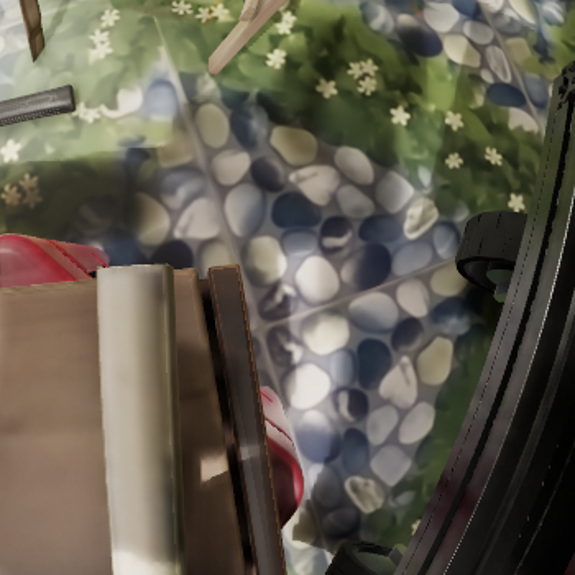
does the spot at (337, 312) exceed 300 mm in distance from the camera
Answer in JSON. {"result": true}
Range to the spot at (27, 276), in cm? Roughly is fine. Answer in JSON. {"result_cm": 26}
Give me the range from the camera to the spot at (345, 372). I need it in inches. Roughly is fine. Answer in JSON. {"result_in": 22}
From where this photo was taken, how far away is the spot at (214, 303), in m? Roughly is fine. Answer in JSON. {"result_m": 0.18}
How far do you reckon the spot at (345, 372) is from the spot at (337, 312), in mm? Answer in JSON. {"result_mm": 60}
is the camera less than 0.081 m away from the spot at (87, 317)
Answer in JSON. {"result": false}
